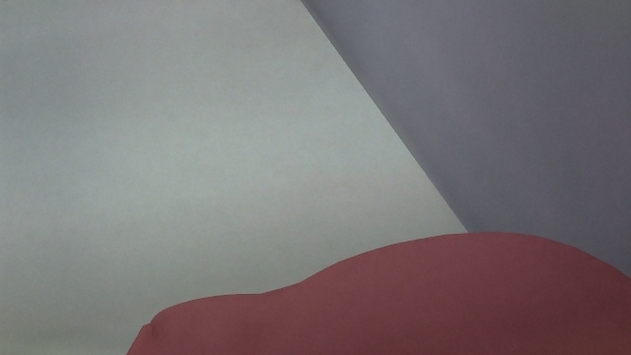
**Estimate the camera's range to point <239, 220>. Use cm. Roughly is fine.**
Approximately 52cm.

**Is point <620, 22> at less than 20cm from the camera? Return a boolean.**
false

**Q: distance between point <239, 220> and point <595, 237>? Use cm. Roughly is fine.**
15cm or so.

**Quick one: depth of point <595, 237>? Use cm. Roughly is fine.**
Depth: 42cm.

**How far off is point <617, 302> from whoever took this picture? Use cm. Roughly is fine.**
Roughly 33cm from the viewpoint.

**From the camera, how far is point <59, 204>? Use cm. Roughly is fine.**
Somewhere near 53cm.

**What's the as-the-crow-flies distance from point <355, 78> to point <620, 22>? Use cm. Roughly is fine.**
Somewhere around 23cm.

